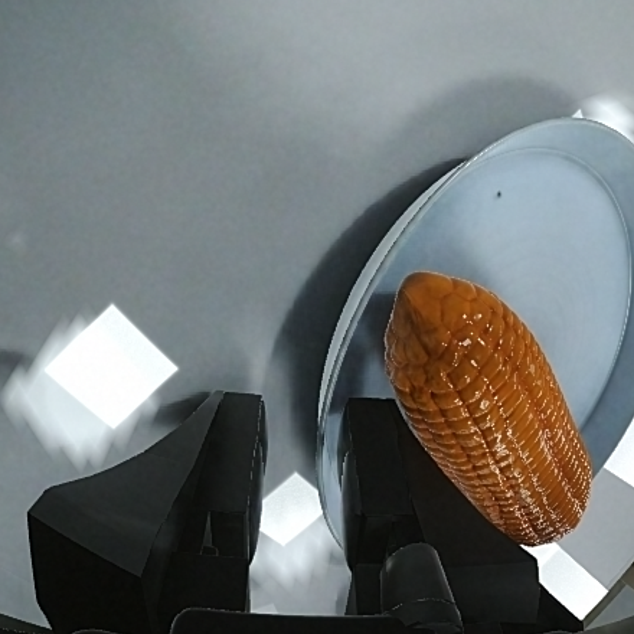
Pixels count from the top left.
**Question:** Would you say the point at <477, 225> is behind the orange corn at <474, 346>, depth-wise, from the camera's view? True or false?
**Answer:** True.

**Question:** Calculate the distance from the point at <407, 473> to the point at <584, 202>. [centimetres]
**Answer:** 12.5 centimetres.

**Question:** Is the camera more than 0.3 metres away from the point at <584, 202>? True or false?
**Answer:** False.

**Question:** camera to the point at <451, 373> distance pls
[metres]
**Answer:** 0.103 metres.

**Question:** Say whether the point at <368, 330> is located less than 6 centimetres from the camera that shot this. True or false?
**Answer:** False.

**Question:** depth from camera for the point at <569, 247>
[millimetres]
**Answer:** 154 millimetres.

